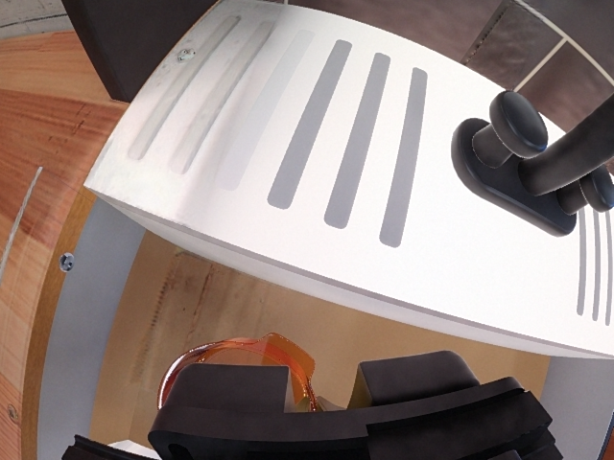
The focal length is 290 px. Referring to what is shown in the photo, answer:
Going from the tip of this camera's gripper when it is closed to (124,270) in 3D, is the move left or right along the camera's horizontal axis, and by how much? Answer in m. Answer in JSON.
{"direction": "left", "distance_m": 0.097}

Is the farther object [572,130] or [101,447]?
[572,130]

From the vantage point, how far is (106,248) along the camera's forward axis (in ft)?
0.35

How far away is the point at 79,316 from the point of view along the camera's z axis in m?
0.10

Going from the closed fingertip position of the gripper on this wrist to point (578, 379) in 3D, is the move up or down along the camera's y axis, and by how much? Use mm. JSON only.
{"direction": "down", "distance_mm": 24}

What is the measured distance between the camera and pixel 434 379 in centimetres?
3.9

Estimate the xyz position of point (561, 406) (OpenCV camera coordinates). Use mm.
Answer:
(203, 141, 134)

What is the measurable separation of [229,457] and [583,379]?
0.26 meters

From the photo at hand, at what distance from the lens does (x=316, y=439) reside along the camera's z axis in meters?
0.03

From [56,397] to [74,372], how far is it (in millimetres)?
17

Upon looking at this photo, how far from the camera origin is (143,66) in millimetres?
88

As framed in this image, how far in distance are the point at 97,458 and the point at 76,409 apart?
123 millimetres

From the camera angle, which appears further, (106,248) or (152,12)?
(106,248)

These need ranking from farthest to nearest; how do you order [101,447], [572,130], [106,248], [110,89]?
[106,248], [110,89], [572,130], [101,447]

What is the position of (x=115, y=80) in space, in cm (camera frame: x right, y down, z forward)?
(-6.9, -5.4, 7.9)

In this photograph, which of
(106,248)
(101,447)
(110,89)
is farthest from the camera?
(106,248)

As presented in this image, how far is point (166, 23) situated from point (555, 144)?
0.507 feet

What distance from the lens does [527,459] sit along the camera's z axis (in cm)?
2.4

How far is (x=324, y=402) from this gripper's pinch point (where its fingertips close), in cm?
3.3

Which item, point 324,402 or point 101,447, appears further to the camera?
point 324,402

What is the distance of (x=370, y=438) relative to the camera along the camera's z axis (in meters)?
0.03

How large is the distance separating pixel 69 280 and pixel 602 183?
8.23 inches

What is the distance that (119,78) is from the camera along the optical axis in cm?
7.8

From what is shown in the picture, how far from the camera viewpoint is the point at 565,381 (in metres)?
0.14

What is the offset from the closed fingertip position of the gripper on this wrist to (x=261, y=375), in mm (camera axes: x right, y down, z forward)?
(-10, -70, -95)

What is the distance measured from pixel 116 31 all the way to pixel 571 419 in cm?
34.3

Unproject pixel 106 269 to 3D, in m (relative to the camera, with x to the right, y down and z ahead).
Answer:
(-0.093, 0.018, 0.111)
